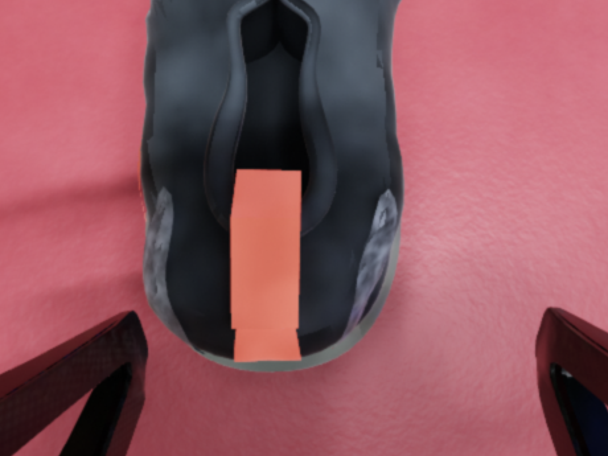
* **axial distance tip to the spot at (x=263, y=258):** 11mm.
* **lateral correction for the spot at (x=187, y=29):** Left.
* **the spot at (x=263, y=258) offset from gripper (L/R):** Left by 18mm.
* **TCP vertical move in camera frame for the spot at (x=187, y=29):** Up.
